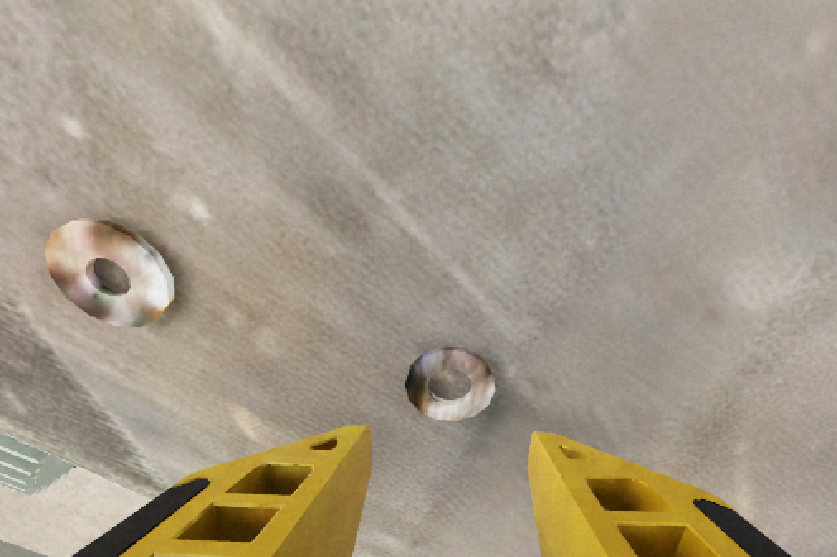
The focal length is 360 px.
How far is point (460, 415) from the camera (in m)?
0.110
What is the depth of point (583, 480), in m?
0.066
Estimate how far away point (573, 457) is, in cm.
7.9
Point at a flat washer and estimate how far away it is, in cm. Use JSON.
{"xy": [424, 369], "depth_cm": 10.3}
